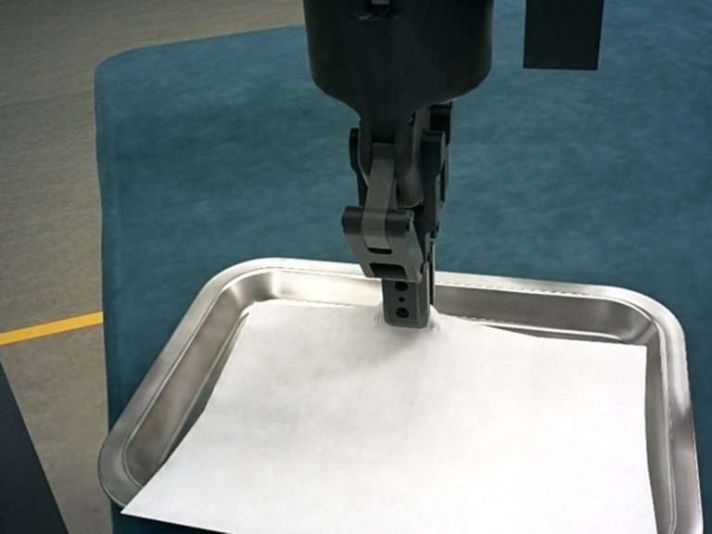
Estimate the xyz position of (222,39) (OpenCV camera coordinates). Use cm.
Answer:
(-13.3, -22.8, 87.0)

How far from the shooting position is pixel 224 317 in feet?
1.578

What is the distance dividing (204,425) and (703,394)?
240 mm

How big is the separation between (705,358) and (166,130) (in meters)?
0.452

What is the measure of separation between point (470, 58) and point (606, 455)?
0.180 metres

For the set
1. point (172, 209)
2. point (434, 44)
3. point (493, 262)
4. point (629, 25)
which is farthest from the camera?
point (629, 25)

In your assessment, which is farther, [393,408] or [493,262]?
[493,262]

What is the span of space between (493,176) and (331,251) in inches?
5.50

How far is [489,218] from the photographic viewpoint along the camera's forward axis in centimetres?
56.5

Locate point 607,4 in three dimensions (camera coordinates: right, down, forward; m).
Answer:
(0.255, -0.266, 0.881)

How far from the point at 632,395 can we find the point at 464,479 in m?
0.096

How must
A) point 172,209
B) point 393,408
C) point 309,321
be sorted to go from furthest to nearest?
point 172,209 > point 309,321 > point 393,408

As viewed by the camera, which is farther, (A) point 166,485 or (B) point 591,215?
(B) point 591,215

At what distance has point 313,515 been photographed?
1.146 ft

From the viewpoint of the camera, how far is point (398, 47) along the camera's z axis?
316 mm

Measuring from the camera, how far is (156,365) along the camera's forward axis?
43.6cm

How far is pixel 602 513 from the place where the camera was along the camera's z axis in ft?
1.135

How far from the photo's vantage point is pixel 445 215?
0.571m

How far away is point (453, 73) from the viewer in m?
0.327

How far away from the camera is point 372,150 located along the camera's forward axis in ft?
1.121

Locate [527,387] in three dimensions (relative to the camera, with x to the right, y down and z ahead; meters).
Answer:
(0.081, 0.058, 0.414)

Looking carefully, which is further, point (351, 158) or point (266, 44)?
point (266, 44)

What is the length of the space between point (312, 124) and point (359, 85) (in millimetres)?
372
